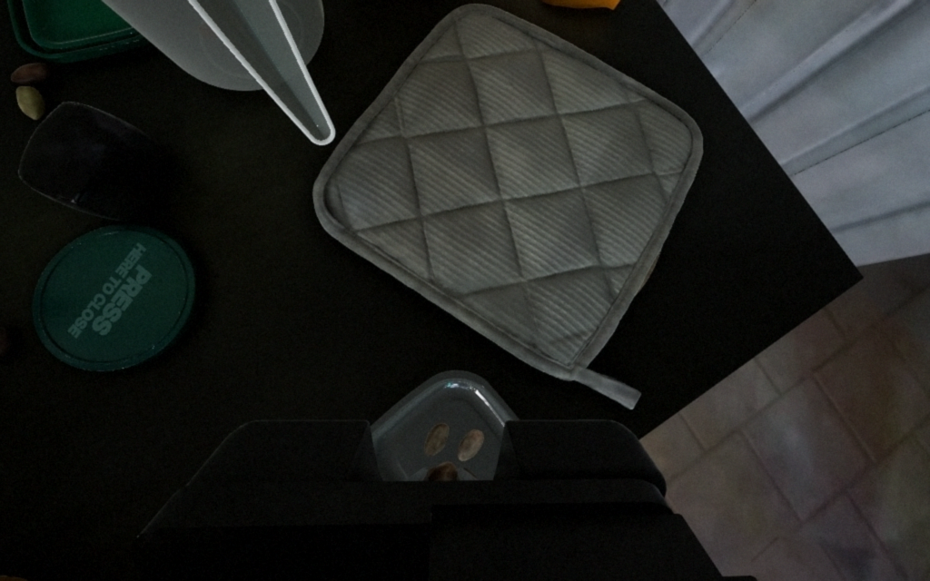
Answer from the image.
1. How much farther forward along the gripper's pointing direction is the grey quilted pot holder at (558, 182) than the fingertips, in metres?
Around 0.111 metres forward.
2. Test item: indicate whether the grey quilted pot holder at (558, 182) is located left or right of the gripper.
Right, I think.
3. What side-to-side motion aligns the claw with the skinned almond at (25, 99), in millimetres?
261 millimetres to the left or so.
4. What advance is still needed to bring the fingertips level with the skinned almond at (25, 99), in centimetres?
Close to 13.7 centimetres.
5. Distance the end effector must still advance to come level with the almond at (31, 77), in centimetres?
About 14.6 centimetres along the axis.
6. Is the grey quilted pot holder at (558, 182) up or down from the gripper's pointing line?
Move up.
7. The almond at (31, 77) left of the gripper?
yes
